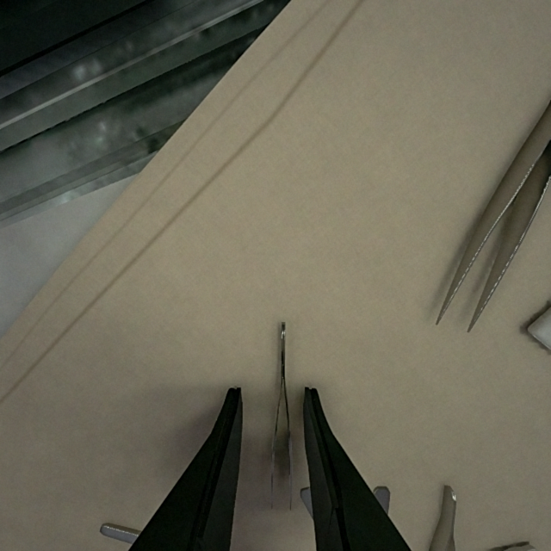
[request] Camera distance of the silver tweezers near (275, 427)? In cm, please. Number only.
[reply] 11.1
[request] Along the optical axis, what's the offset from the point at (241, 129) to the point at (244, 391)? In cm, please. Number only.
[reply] 3.3
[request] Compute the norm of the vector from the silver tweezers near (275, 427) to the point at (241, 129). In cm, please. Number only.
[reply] 15.4
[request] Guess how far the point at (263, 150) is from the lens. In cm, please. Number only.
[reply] 8.6
